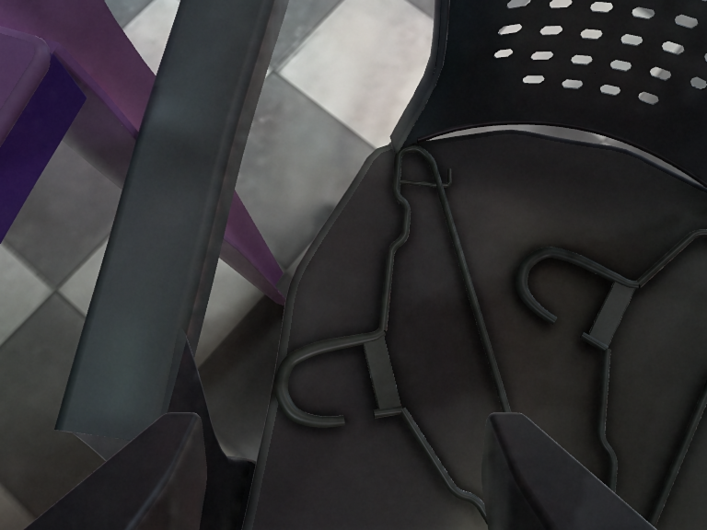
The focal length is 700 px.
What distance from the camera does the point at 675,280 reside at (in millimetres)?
563

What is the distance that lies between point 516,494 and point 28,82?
0.260m

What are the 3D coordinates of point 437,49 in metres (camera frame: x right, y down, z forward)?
(0.061, -0.157, 0.512)

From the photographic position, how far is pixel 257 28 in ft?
1.226

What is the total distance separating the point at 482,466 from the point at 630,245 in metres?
0.536

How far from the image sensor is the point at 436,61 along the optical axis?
52.2cm

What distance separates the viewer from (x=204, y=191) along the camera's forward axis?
35.0 cm

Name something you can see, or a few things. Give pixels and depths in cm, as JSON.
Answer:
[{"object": "dark grey hanger", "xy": [598, 340], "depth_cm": 53.6}]

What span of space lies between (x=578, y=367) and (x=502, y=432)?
19.45 inches

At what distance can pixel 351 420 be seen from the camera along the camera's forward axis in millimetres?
511

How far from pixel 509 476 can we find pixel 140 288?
0.290m

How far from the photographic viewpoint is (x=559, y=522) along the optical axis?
0.200 feet

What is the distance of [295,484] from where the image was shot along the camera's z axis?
488 millimetres

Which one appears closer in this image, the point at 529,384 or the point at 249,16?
the point at 249,16

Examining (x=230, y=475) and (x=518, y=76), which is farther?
(x=518, y=76)

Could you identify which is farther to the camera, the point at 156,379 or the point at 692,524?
the point at 692,524

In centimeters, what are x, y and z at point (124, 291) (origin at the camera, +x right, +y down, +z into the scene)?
(-10.9, 1.2, 33.4)

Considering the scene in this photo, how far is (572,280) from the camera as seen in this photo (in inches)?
22.29
